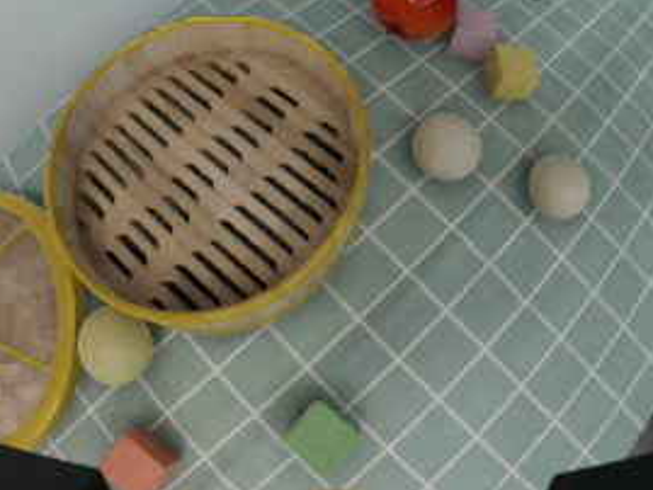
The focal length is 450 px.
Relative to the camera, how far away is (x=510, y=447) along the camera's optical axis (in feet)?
0.900

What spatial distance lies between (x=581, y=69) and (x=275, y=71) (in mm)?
287

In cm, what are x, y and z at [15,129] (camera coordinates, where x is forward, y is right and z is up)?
(32.5, -27.6, 9.8)

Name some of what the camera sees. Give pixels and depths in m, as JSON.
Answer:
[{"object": "white bun", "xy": [440, 158], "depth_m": 0.299}, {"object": "bamboo steamer basket", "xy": [78, 154], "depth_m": 0.301}, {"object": "yellow cube", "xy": [503, 73], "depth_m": 0.313}, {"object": "green cube", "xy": [307, 435], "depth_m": 0.248}, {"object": "yellow bun", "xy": [122, 360], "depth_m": 0.258}]

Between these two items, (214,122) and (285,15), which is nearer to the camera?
(214,122)

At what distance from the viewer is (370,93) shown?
0.346 m

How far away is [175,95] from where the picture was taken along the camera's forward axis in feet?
1.034

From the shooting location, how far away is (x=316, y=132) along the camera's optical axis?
0.306 metres

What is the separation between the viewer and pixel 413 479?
271 mm

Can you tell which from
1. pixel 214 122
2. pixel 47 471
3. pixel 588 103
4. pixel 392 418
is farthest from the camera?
pixel 588 103

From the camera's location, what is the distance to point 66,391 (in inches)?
10.66

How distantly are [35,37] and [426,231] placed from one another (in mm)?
339

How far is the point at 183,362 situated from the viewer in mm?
291

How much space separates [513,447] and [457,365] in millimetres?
74

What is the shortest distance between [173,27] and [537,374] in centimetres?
36.4

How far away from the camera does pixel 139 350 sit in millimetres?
266

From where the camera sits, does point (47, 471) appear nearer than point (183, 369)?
Yes

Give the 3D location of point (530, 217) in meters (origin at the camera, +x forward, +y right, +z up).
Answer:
(0.319, 0.155, 0.020)
